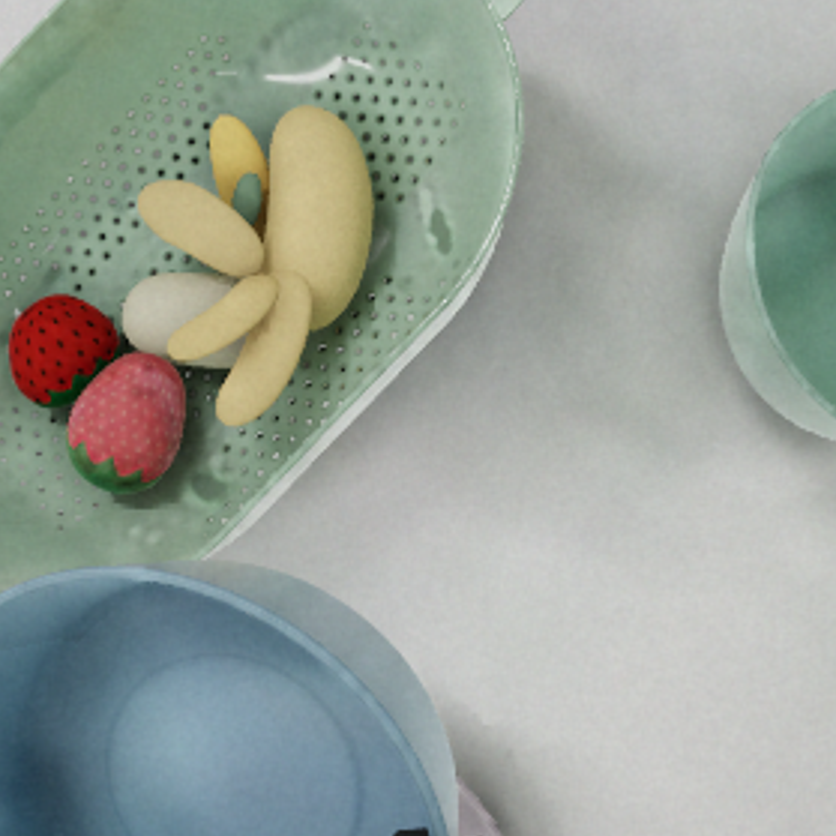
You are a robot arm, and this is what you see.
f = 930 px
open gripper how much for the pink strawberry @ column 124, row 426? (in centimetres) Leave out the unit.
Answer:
4.3
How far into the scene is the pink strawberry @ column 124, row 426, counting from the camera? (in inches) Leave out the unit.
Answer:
12.8
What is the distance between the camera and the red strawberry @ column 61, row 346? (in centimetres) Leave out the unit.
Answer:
33.2
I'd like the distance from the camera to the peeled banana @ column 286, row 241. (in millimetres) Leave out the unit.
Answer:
325
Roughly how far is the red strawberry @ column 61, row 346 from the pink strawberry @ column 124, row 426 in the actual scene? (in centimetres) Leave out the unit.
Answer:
4.2
